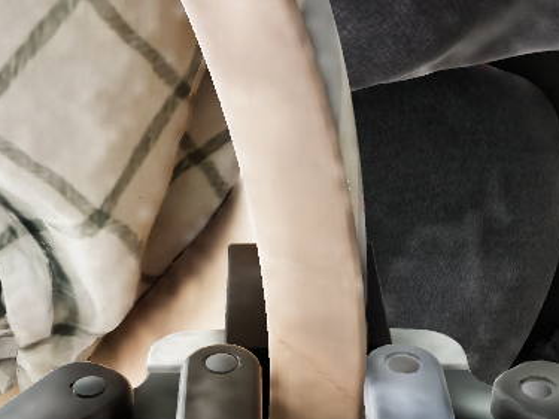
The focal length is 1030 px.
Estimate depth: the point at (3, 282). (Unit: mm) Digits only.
268
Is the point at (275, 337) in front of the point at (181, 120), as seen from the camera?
Yes
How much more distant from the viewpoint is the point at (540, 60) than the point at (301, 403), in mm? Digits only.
565
